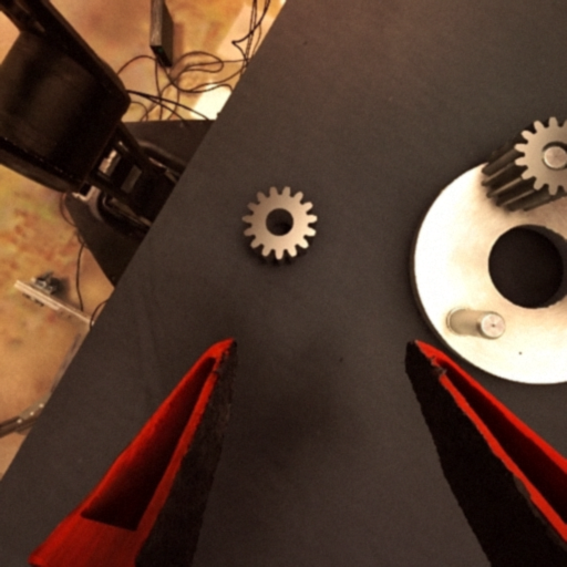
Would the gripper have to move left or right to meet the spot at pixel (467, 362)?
right
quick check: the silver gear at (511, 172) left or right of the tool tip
right
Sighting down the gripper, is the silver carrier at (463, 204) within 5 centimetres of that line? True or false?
false
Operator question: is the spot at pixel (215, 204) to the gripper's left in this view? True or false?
true
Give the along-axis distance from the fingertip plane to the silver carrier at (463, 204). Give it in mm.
95 millimetres
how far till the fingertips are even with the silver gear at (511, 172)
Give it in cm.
8.5 centimetres
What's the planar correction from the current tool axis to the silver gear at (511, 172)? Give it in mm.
right: 107 millimetres, up: 57 millimetres
